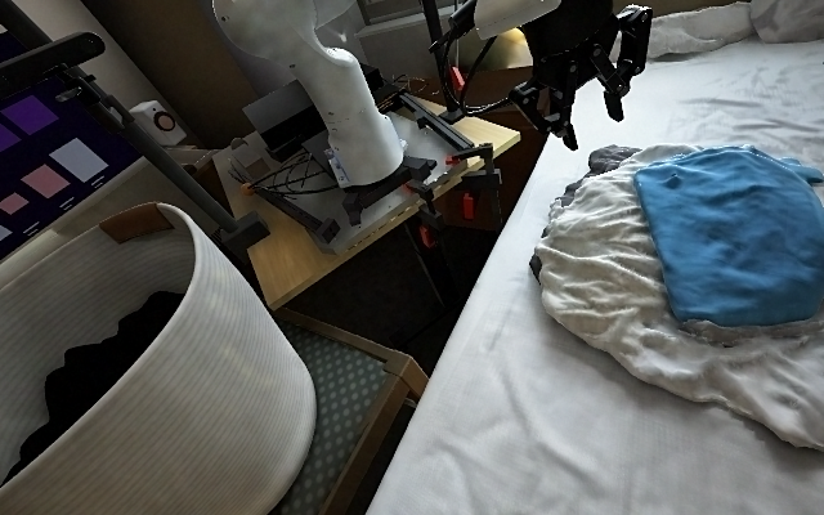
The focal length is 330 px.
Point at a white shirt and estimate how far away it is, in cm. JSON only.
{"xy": [618, 317], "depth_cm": 46.5}
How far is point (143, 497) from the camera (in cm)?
31.8
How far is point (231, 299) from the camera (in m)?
0.387
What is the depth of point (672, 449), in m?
0.395
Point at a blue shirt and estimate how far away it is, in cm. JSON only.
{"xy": [699, 214], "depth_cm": 47.8}
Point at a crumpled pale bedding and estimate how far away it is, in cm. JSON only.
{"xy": [707, 26], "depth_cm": 88.0}
